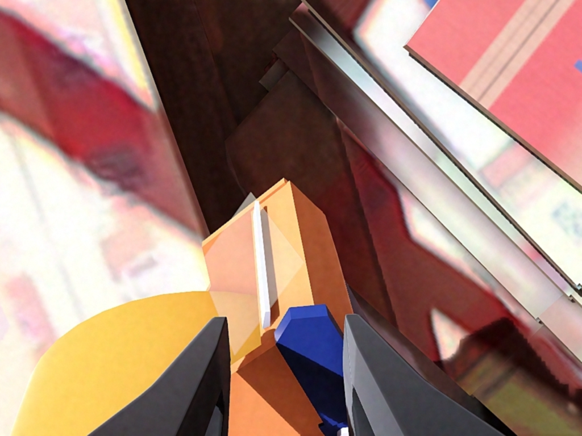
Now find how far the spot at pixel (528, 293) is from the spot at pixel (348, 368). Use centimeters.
approx 31.7 cm

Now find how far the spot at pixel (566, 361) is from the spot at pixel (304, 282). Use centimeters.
approx 35.3 cm

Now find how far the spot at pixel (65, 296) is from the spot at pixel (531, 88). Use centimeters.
approx 25.2 cm

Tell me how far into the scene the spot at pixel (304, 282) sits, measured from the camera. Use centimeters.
Maybe 13.0 cm.

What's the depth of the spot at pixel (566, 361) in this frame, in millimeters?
409 mm or so.

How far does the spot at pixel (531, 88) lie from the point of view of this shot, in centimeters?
Approximately 29.5 cm.

